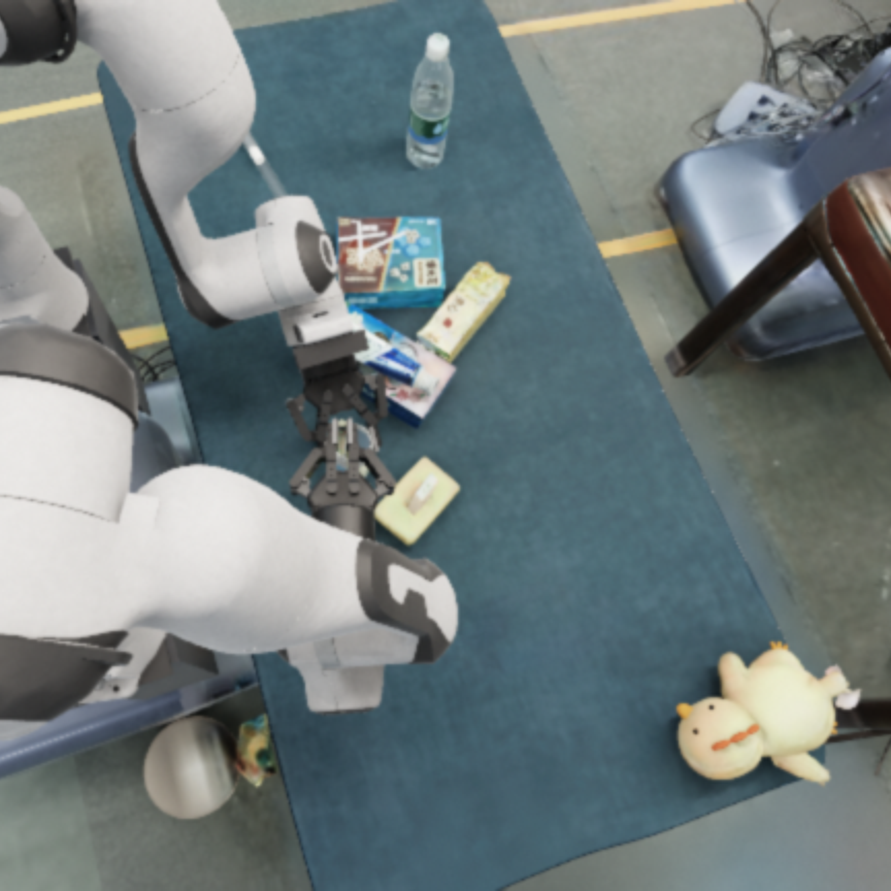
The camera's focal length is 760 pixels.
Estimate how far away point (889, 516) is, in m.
1.973
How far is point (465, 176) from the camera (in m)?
1.303
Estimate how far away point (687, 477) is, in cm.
115.6
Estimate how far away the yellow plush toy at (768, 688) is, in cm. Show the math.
Physical size ≈ 15.6 cm
Opposite edges: (765, 756), (771, 641)
Apparent size = sqrt((771 - 765)^2 + (756 - 641)^2) = 115 px
Distance = focal length * physical size / apparent size = 760 * 15.6 / 115 = 103.1 cm
